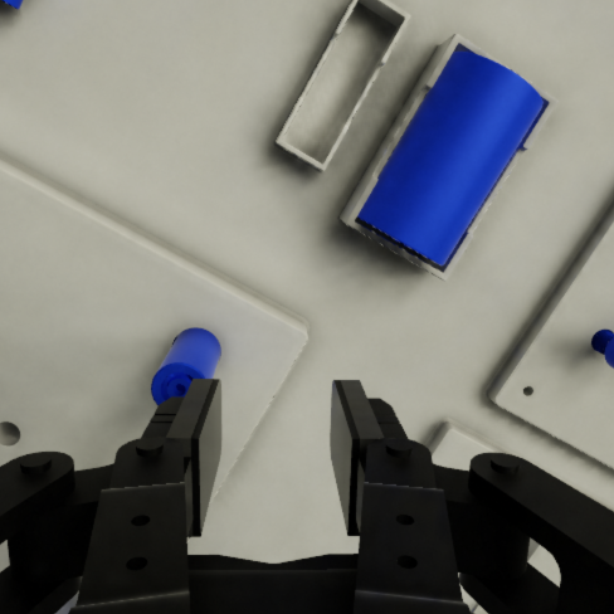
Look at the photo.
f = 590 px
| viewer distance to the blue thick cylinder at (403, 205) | 17.7 centimetres |
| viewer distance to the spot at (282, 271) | 21.2 centimetres |
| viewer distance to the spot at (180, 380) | 16.7 centimetres |
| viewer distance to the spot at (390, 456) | 11.0 centimetres |
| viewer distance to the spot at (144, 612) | 6.0 centimetres |
